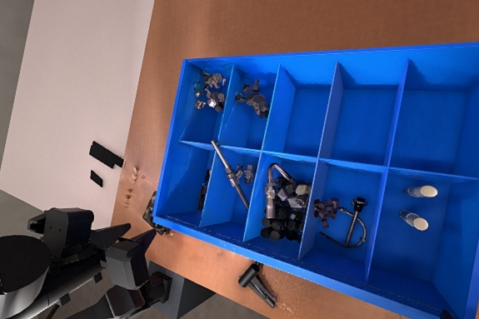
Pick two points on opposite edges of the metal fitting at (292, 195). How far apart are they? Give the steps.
Actual span ≈ 4.7 cm
Edge pixels: (291, 207), (295, 183)
Span in the image = √((295 − 291)² + (207 − 183)²) = 24 px
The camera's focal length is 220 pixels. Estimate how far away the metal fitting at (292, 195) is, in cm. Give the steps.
Distance from the camera = focal length × actual span ÷ span in the image = 220 × 4.7 ÷ 24 = 43.1 cm
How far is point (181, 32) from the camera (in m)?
0.691
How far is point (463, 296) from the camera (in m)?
0.275
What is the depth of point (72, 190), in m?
0.862
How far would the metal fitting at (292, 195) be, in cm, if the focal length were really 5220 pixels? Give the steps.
Distance from the camera = focal length × actual span ÷ span in the image = 5220 × 4.7 ÷ 24 = 1022.2 cm
